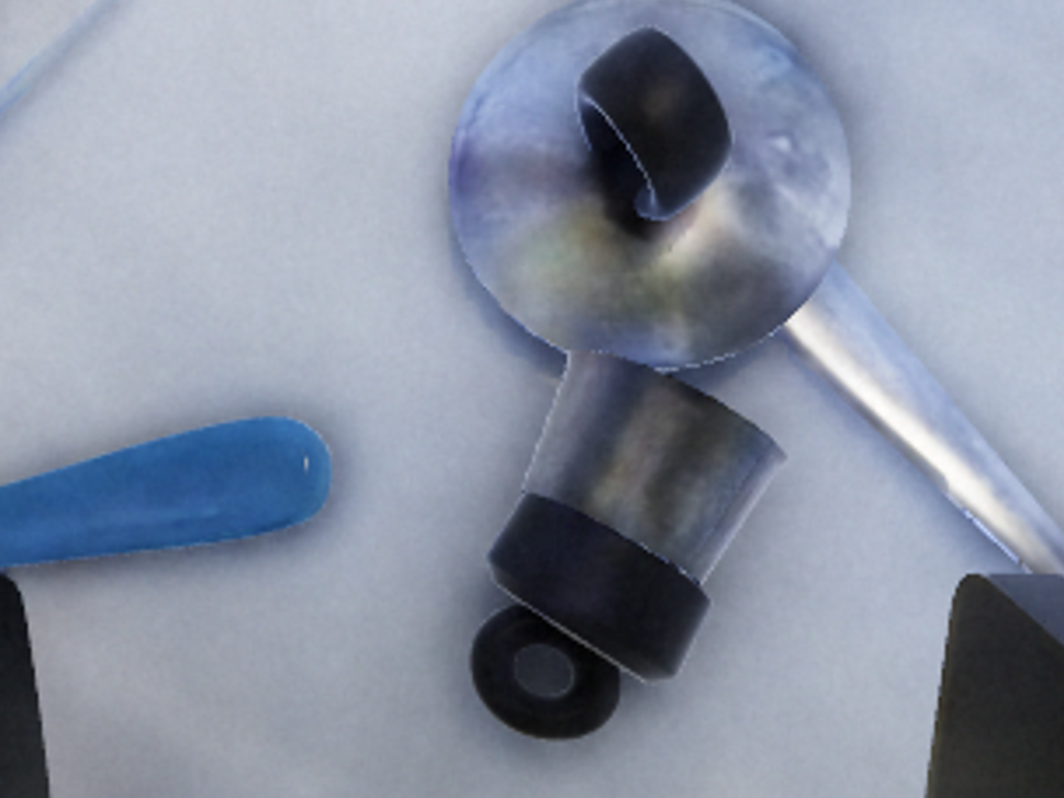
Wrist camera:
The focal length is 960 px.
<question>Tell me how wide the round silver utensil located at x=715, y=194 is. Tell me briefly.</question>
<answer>Roughly 3.0 in.</answer>
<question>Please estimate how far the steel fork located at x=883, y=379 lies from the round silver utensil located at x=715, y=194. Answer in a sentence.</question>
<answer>It's about 1.9 in.</answer>
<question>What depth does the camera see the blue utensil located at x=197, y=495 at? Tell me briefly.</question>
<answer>Around 6.9 in.</answer>
